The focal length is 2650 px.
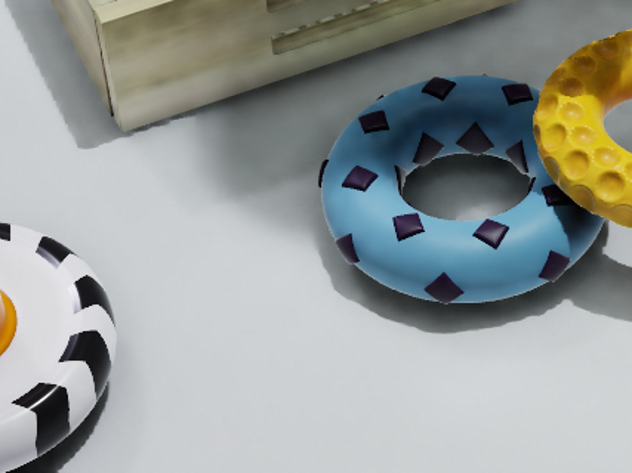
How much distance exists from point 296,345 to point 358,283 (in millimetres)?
33

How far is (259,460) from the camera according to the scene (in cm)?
83.4

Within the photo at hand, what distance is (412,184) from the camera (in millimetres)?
914

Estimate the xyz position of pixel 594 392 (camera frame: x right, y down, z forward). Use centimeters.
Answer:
(8.9, 5.0, 84.4)

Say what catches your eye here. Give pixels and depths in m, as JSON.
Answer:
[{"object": "blue ring", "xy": [431, 262], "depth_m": 0.855}]

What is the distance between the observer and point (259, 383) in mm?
856

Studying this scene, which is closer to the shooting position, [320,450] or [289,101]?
[320,450]

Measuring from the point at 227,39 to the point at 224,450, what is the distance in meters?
0.164

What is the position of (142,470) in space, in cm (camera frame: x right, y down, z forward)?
(-5.5, 7.4, 83.5)

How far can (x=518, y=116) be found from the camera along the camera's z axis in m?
0.895

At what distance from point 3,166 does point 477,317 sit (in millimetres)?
183

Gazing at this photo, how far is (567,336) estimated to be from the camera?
86.1 centimetres

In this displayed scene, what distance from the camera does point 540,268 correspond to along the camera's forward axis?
85.8 cm

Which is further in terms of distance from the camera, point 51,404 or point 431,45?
point 431,45

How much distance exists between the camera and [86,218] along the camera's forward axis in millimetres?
914

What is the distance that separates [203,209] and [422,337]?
0.320 feet

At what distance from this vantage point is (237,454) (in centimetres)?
83.7

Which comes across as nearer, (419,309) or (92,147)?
(419,309)
